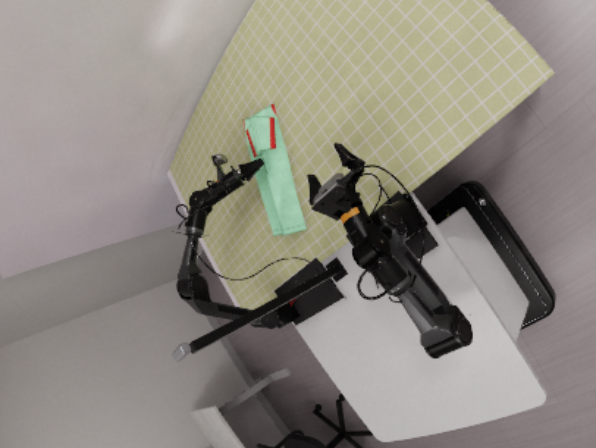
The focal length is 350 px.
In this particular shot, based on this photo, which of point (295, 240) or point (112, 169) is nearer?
point (295, 240)

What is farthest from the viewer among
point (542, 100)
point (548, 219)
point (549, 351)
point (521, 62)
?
point (549, 351)

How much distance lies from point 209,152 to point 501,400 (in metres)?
1.31

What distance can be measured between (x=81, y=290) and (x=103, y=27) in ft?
6.63

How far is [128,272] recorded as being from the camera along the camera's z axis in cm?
245.0

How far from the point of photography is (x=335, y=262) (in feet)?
3.35

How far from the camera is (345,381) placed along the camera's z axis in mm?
1143

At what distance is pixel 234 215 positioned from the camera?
1320 millimetres

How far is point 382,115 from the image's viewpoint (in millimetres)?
794

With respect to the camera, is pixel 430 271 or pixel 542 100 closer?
pixel 430 271

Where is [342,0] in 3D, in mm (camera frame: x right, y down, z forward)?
(101, -577, 776)

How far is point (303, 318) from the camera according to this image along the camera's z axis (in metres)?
1.19

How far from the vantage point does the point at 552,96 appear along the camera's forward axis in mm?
1026

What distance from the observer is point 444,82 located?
667 mm

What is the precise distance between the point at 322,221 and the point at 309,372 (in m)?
1.89

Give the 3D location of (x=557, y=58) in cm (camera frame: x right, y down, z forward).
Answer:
(96.9, -63.6, 96.6)

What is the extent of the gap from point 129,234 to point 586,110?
93.10 inches

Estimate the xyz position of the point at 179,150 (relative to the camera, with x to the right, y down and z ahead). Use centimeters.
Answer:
(-54.0, -32.5, 151.0)

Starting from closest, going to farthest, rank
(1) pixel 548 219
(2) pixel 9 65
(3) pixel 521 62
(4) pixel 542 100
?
1. (3) pixel 521 62
2. (2) pixel 9 65
3. (4) pixel 542 100
4. (1) pixel 548 219

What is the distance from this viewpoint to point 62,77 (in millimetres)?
820

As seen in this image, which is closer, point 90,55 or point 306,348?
point 90,55

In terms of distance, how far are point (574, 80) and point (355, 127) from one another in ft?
3.07

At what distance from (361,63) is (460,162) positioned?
80.9 centimetres
